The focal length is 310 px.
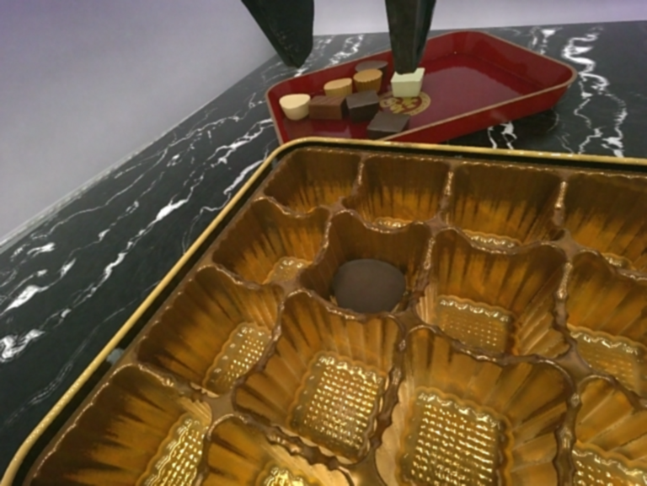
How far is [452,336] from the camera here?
136 mm

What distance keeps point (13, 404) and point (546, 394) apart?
0.788 ft

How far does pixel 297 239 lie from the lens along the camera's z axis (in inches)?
6.44

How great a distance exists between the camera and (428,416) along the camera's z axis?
0.386 ft

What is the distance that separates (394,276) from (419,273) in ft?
0.078

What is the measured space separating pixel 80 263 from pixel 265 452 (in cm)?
20.8

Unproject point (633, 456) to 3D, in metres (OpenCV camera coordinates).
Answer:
(0.094, 0.065, 0.095)

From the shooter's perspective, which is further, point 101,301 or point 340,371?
point 101,301

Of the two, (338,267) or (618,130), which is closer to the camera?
(338,267)

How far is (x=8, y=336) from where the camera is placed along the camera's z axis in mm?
195

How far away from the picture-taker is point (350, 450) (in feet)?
0.377

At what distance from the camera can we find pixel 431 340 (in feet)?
0.320

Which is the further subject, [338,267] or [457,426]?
[338,267]

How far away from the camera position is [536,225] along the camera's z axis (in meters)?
0.142

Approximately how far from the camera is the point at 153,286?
20.2cm

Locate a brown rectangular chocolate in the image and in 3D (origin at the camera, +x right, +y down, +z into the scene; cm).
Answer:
(316, 106), at (-0.7, -12.9, 29.7)

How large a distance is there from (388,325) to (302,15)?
0.113 metres

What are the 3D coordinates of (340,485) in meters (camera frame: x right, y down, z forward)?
(0.005, 0.067, 0.087)

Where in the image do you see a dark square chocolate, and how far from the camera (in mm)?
(366, 107), 275 mm
